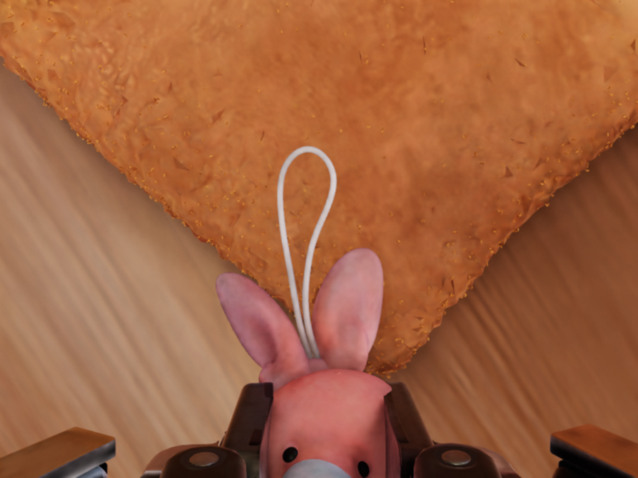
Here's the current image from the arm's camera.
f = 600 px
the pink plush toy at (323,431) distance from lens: 11 cm.
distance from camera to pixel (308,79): 18 cm.
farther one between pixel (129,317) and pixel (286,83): Pixel (129,317).
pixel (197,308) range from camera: 21 cm.
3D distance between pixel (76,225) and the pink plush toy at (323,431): 13 cm.
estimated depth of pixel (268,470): 11 cm.
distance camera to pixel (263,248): 18 cm.
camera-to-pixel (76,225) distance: 20 cm.
